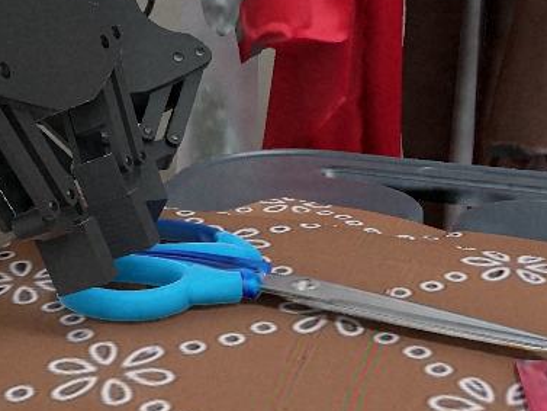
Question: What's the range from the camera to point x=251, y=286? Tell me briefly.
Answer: Maybe 31.4 centimeters.

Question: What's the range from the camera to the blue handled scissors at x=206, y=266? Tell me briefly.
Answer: Maybe 32.3 centimeters.

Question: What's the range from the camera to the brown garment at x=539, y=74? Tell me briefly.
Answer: Maybe 77.1 centimeters.

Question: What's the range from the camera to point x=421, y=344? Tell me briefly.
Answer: Maybe 29.6 centimeters.

